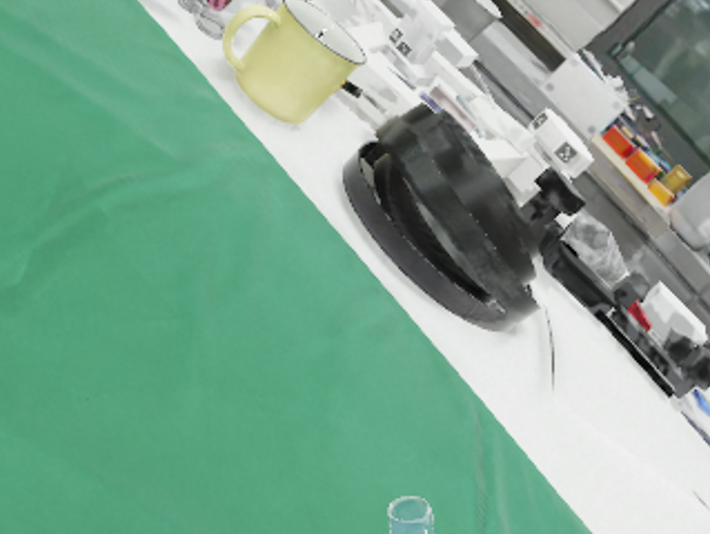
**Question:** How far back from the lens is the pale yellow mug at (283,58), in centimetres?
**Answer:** 72.6 cm from the camera.

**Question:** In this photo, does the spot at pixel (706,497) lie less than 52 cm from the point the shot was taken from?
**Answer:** no

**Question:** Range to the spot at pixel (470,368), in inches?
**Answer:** Looks like 26.7 in.

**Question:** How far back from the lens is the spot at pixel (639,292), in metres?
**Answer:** It's roughly 1.107 m from the lens.

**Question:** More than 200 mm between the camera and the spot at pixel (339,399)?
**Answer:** yes

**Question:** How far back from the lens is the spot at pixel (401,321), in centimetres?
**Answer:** Maybe 59.2 cm.

